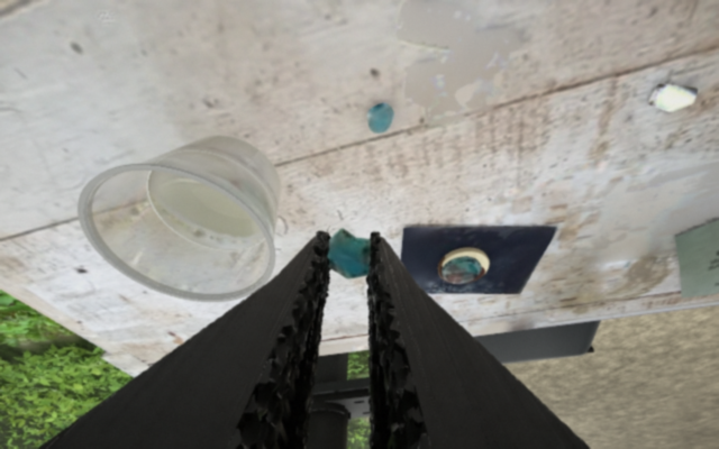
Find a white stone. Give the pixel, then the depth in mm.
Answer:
(674, 94), 151 mm

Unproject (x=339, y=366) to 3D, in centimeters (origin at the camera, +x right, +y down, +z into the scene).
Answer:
(-3.0, 21.9, 43.8)

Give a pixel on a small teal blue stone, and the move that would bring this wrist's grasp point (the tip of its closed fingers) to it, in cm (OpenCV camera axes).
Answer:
(382, 116), offset (1.6, -6.9, 5.9)

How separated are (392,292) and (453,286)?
212 mm

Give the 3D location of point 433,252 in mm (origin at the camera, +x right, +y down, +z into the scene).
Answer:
(59, 22, 228)

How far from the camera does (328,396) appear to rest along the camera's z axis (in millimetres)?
388

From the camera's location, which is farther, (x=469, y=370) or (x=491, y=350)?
(x=491, y=350)

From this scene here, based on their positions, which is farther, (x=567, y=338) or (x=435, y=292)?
(x=567, y=338)

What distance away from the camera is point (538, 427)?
0.034 metres

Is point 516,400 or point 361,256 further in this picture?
point 361,256

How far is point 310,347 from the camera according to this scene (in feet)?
0.259

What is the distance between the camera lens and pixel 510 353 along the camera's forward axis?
2.189ft

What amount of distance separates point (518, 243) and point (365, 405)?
1.030ft

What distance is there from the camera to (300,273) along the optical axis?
6.8cm

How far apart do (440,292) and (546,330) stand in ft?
1.652

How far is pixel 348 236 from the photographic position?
0.093 metres

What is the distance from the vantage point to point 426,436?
0.032 meters

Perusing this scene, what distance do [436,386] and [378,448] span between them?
0.045m

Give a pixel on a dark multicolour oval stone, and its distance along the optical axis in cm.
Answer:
[456,275], 22.9 cm

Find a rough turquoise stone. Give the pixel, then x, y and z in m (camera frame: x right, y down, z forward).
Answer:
[352, 250], at (-0.002, 0.009, 0.095)

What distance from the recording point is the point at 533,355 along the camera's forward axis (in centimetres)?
67.2
